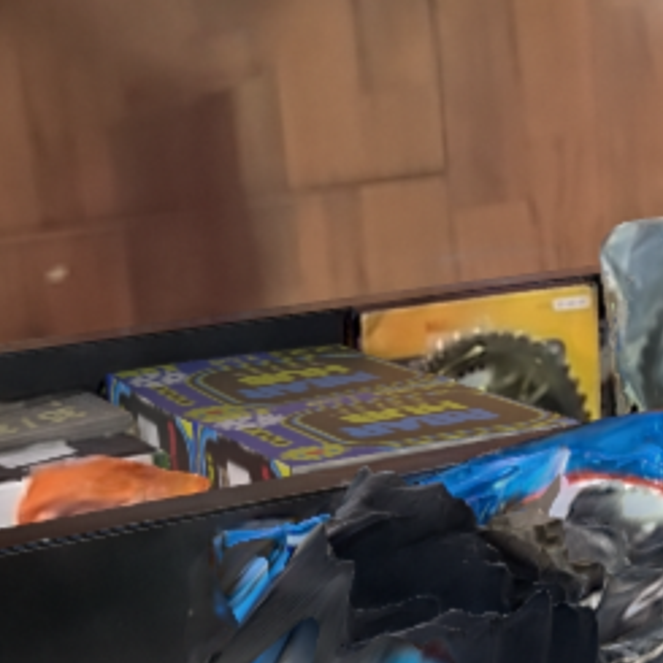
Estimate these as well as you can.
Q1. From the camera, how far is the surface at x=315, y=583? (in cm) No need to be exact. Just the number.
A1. 53

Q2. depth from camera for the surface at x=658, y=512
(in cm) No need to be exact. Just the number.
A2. 62

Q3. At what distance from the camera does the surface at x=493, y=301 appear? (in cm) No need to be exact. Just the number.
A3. 113

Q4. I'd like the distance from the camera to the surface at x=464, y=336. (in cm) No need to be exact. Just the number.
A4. 113

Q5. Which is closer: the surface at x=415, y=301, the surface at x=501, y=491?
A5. surface at x=501, y=491

